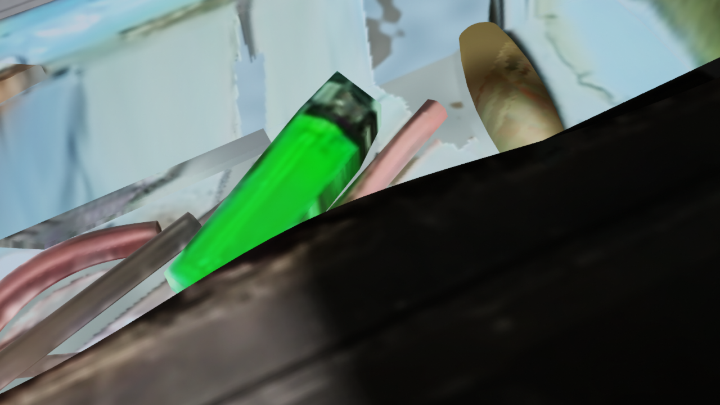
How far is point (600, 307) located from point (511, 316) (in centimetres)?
1.3

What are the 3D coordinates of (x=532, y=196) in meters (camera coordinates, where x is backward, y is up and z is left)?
(-0.127, 0.001, -0.028)

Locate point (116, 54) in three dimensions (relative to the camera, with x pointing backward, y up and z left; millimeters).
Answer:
(-201, 38, 63)

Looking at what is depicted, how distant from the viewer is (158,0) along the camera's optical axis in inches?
8.32

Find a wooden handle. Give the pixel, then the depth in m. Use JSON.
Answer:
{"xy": [518, 118], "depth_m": 0.229}

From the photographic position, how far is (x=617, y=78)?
10.16 inches

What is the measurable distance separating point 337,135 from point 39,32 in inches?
3.29

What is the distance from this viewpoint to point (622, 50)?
0.265 metres

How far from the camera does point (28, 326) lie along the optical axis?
0.214 meters

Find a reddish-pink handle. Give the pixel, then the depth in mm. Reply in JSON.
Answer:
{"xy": [89, 248], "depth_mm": 217}

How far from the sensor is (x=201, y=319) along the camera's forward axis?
0.117 m

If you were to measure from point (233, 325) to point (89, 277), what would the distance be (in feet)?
0.398

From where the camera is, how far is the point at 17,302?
0.211m

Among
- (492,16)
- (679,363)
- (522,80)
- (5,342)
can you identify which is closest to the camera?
(679,363)

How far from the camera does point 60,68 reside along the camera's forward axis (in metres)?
0.199

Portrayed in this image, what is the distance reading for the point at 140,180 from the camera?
0.236 meters

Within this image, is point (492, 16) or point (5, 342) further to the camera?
point (492, 16)

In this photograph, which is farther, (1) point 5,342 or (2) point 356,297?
(1) point 5,342

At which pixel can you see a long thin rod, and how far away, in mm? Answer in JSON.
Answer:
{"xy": [94, 293], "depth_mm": 204}
